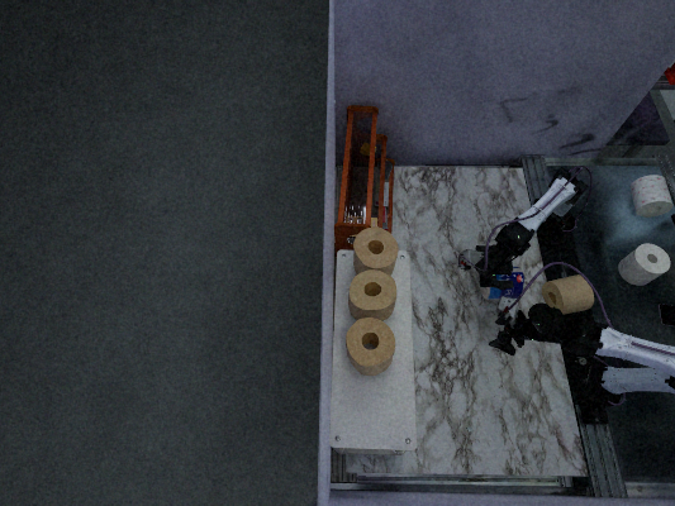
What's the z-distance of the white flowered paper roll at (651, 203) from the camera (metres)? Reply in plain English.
From where the picture was taken, the white flowered paper roll at (651, 203) is about 1.59 meters away.
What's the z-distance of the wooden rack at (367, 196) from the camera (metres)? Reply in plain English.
From where the picture was taken, the wooden rack at (367, 196) is about 1.37 meters away.
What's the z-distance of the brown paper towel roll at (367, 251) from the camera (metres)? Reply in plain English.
From where the picture was taken, the brown paper towel roll at (367, 251) is about 1.11 meters away.
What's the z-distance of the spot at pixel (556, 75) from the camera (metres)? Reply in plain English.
From where the picture was taken, the spot at pixel (556, 75) is about 1.44 meters away.
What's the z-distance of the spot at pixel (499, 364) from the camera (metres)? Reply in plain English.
From where the picture was taken, the spot at pixel (499, 364) is about 1.43 meters away.
